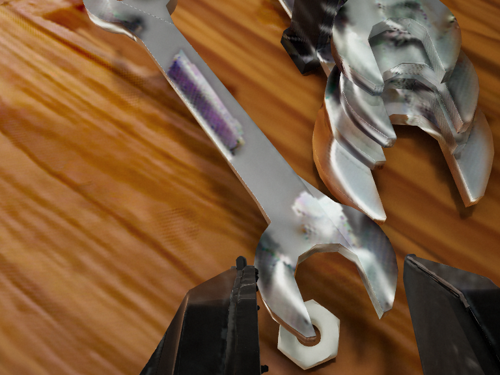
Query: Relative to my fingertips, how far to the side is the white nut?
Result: 0.2 inches to the right, more or less.
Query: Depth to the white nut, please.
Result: The white nut sits about 5.2 inches away.
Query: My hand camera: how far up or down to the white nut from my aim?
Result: 1.3 inches down relative to the gripper axis.
